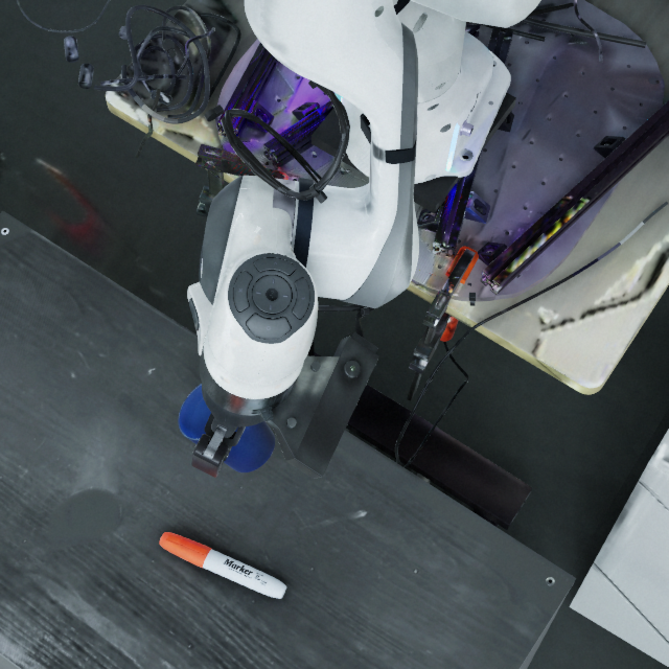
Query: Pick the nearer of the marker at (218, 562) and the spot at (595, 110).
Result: marker at (218, 562)
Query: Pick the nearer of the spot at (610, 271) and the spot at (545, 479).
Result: spot at (610, 271)
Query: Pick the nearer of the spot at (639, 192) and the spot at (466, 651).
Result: spot at (466, 651)
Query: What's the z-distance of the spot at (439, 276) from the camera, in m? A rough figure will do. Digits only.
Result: 1.6
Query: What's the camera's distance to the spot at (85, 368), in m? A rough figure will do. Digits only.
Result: 1.6
